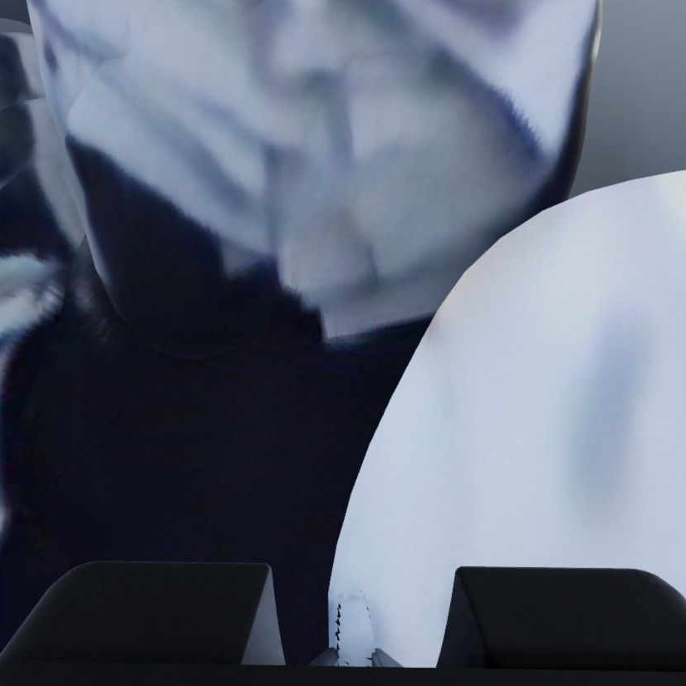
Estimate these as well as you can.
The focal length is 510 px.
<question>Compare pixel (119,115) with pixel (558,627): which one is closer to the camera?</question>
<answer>pixel (558,627)</answer>
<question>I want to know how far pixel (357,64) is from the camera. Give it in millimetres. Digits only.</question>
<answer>351</answer>
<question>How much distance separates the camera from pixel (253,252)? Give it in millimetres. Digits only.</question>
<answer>326</answer>
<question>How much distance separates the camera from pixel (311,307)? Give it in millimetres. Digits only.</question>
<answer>321</answer>
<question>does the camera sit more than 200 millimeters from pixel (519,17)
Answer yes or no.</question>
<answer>yes</answer>
